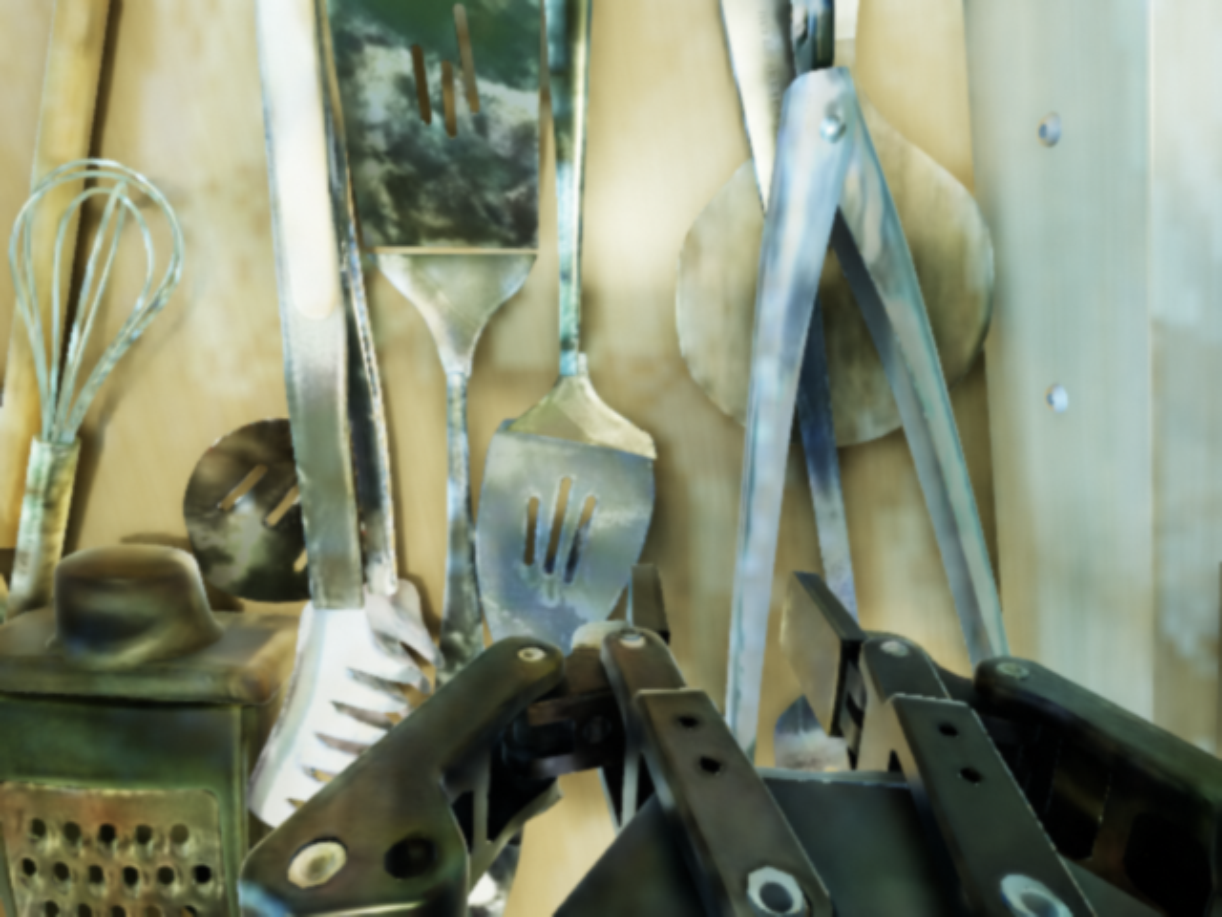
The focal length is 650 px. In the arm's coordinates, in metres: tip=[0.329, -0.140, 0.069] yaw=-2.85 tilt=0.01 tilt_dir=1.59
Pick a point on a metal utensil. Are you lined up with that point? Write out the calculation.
Metal utensil: pixel (562, 421)
Where the gripper would land: (683, 512)
Gap right in the image ≈ -0.045 m
Gap up in the image ≈ 0.032 m
Image right, in the arm's axes = (cos(yaw), sin(yaw)) = (cos(-2.85), sin(-2.85)) = (-0.958, -0.287)
Image up, in the arm's axes = (-sin(yaw), cos(yaw)) = (0.287, -0.958)
Move = gap right × image right + gap up × image up = -0.045 × (-0.958, -0.287) + 0.032 × (0.287, -0.958) = (0.052, -0.018) m
Target = tip + move = (0.329, -0.140) + (0.052, -0.018) = (0.381, -0.158) m
Distance to move = √(0.052² + (-0.018)²) = 0.055 m
Lined up (within 0.02 m)? 0.055 ≥ 0.02, so no
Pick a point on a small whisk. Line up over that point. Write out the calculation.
Small whisk: pixel (52, 482)
Where the gripper would land: (683, 512)
Gap right in the image ≈ -0.211 m
Gap up in the image ≈ 0.008 m
Image right, in the arm's axes = (cos(yaw), sin(yaw)) = (cos(-2.85), sin(-2.85)) = (-0.958, -0.287)
Image up, in the arm's axes = (-sin(yaw), cos(yaw)) = (0.287, -0.958)
Move = gap right × image right + gap up × image up = -0.211 × (-0.958, -0.287) + 0.008 × (0.287, -0.958) = (0.204, 0.053) m
Target = tip + move = (0.329, -0.140) + (0.204, 0.053) = (0.533, -0.087) m
Distance to move = √(0.204² + 0.053²) = 0.211 m
Already lined up (within 0.02 m)? 0.211 ≥ 0.02, so no
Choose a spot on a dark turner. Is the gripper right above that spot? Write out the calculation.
Dark turner: pixel (436, 188)
Where the gripper would land: (683, 512)
Gap right in the image ≈ -0.084 m
Gap up in the image ≈ 0.105 m
Image right, in the arm's axes = (cos(yaw), sin(yaw)) = (cos(-2.85), sin(-2.85)) = (-0.958, -0.287)
Image up, in the arm's axes = (-sin(yaw), cos(yaw)) = (0.287, -0.958)
Move = gap right × image right + gap up × image up = -0.084 × (-0.958, -0.287) + 0.105 × (0.287, -0.958) = (0.111, -0.076) m
Target = tip + move = (0.329, -0.140) + (0.111, -0.076) = (0.440, -0.216) m
Distance to move = √(0.111² + (-0.076)²) = 0.135 m
Lined up (within 0.02 m)? 0.135 ≥ 0.02, so no
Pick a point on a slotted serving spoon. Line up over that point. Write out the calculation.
Slotted serving spoon: pixel (268, 554)
Where the gripper would land: (683, 512)
Gap right in the image ≈ -0.151 m
Gap up in the image ≈ -0.022 m
Image right, in the arm's axes = (cos(yaw), sin(yaw)) = (cos(-2.85), sin(-2.85)) = (-0.958, -0.287)
Image up, in the arm's axes = (-sin(yaw), cos(yaw)) = (0.287, -0.958)
Move = gap right × image right + gap up × image up = -0.151 × (-0.958, -0.287) + (-0.022) × (0.287, -0.958) = (0.138, 0.064) m
Target = tip + move = (0.329, -0.140) + (0.138, 0.064) = (0.467, -0.076) m
Distance to move = √(0.138² + 0.064²) = 0.152 m
Already lined up (within 0.02 m)? 0.152 ≥ 0.02, so no
